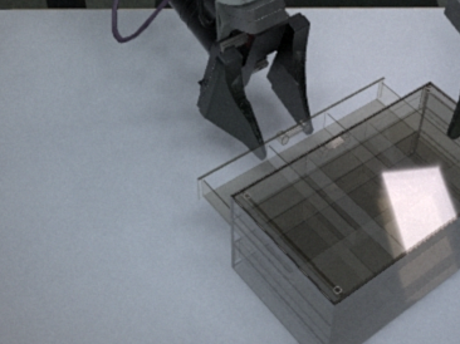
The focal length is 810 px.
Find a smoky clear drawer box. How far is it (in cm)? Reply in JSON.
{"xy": [323, 249], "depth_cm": 64.1}
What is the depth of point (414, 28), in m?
1.01
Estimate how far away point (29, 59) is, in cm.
91.1
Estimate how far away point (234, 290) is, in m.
0.73
